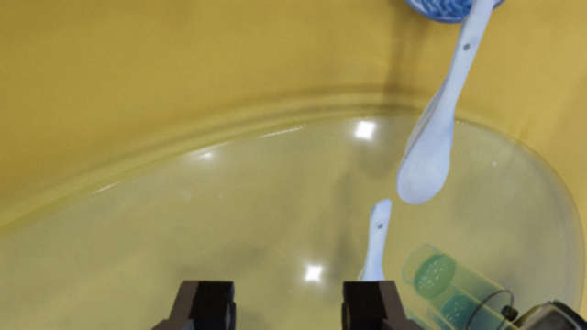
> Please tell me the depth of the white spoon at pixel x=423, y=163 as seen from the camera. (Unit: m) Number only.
0.306
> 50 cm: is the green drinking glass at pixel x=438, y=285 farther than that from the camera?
no
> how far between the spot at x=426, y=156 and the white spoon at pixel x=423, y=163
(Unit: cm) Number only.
0.6
